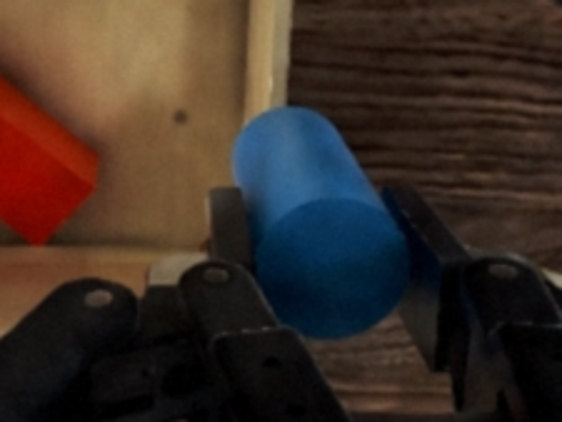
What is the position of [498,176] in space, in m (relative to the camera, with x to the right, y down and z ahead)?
(0.081, -0.015, 0.314)

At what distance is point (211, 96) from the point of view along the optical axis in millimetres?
274

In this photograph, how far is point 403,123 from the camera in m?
0.299

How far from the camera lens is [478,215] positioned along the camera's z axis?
321 mm

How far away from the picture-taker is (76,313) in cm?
11.5

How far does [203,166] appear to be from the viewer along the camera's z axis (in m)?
0.285

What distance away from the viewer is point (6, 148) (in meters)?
0.240

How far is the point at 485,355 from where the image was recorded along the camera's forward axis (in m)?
0.116

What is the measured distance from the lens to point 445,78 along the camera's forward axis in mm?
293

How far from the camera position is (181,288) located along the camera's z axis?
0.124 meters
